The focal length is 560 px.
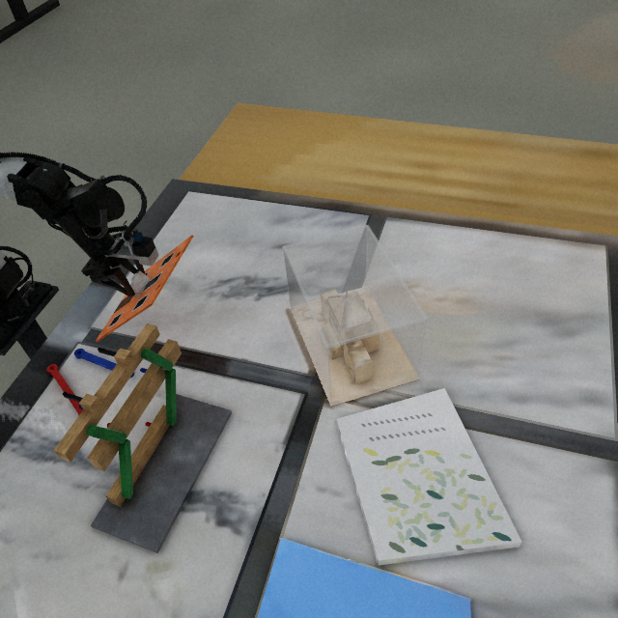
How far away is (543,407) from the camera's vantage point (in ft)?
3.426

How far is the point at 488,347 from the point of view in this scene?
1149 millimetres

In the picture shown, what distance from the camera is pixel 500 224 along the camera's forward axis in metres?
1.412

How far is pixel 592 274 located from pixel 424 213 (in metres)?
0.428

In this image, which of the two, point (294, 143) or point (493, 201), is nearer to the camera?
point (493, 201)

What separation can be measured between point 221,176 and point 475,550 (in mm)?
1261

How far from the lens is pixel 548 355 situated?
3.690 ft

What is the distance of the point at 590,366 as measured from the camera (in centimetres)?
110.1

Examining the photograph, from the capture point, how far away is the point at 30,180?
94.2cm

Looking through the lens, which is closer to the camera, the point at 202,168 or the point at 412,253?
the point at 412,253

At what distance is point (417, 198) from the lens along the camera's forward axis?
1.569 metres

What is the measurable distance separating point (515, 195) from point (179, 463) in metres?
1.143

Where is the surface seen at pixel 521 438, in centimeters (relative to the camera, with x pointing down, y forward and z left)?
(23.4, 100.4, -38.4)

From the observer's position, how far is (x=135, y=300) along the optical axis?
1102mm

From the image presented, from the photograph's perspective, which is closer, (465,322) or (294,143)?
(465,322)

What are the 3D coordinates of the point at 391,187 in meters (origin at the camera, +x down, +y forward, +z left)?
(-0.350, 1.611, -0.239)

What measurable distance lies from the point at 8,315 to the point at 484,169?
4.341ft
